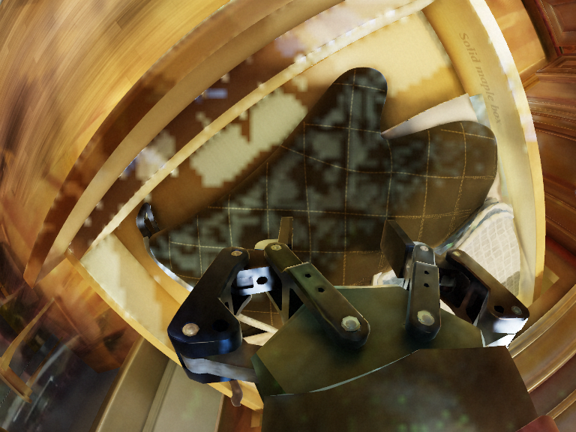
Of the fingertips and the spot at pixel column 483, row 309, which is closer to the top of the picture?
The fingertips
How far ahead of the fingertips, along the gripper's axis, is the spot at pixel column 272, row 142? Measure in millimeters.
68 mm
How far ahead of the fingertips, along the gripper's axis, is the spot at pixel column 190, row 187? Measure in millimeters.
68 mm
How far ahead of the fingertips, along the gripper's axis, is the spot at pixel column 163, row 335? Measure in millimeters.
14 mm
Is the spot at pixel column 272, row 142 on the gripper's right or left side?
Left
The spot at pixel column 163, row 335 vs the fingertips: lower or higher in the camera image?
Lower
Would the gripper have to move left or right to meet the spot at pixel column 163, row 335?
Left
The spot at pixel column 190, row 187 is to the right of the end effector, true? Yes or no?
No
